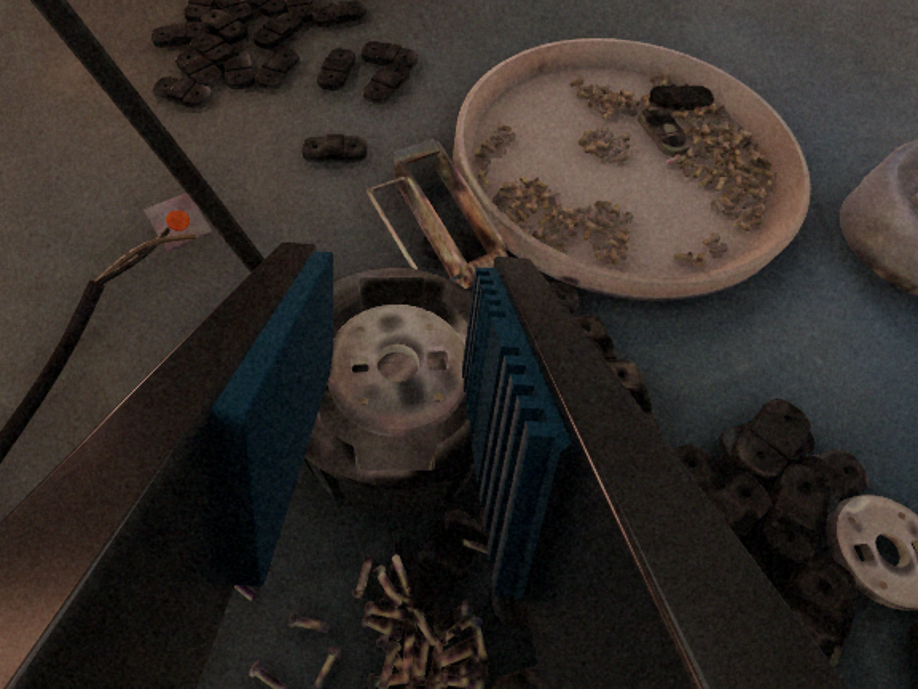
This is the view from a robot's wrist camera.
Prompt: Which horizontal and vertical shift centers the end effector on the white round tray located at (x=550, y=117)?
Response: Right: 53 millimetres, up: 25 millimetres

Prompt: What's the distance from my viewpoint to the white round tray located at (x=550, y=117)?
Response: Roughly 191 millimetres

